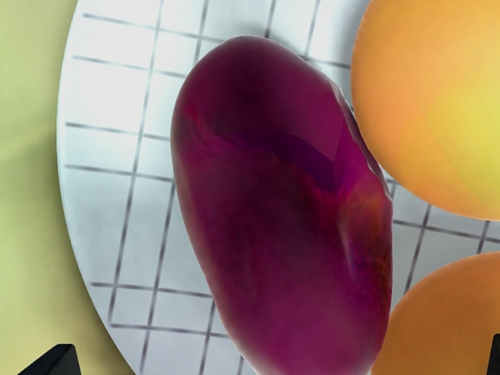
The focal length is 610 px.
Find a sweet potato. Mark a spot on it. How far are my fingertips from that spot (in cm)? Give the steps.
Where the fingertips would meet: pixel (284, 365), depth ≈ 10.8 cm
Sweet potato: pixel (270, 200), depth ≈ 13.5 cm
Forward = object depth − fingertip depth = 13.5 − 10.8 = 2.7 cm
Right of the fingertips ≈ -0.3 cm
Down from the fingertips ≈ -2.8 cm
Straight-line distance = √(forward² + right² + down²) = √(2.7² + (-0.3)² + (-2.8)²) = 3.9 cm
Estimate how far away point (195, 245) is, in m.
0.153
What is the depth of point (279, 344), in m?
0.145
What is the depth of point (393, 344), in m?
0.163
